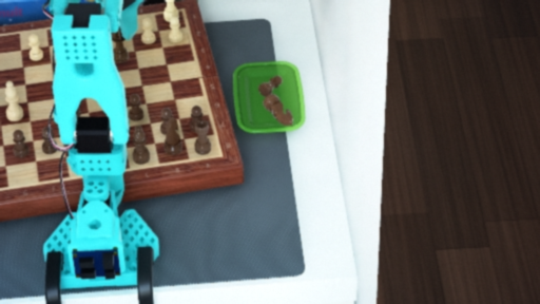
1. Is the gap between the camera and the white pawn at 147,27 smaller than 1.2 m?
no
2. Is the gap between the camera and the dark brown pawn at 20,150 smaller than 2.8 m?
yes
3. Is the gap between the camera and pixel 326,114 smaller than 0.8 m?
no
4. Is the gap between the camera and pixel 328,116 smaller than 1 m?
no
